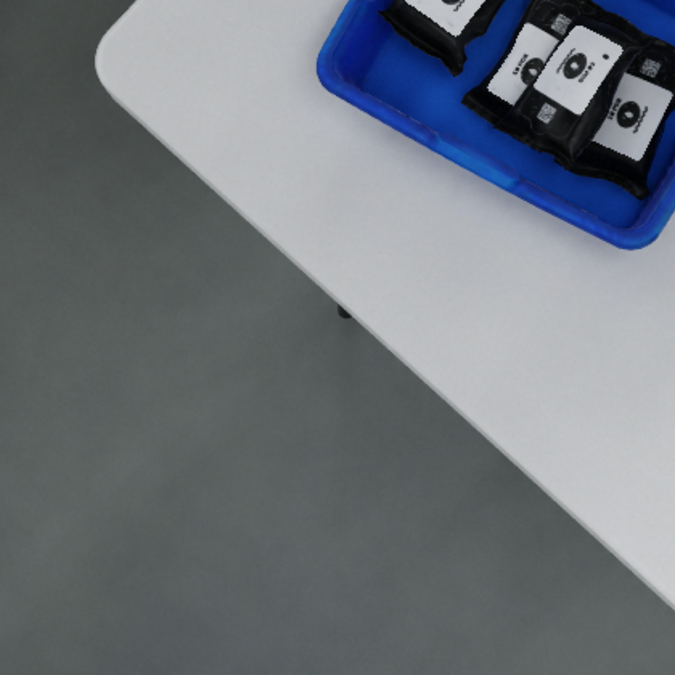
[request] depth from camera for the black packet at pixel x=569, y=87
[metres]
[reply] From the viewpoint of this photo, the black packet at pixel x=569, y=87 is 1.42 meters away.
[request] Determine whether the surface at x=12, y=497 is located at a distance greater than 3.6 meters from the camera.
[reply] No.
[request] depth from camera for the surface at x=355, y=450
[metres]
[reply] The photo places the surface at x=355, y=450 at a depth of 2.23 meters.
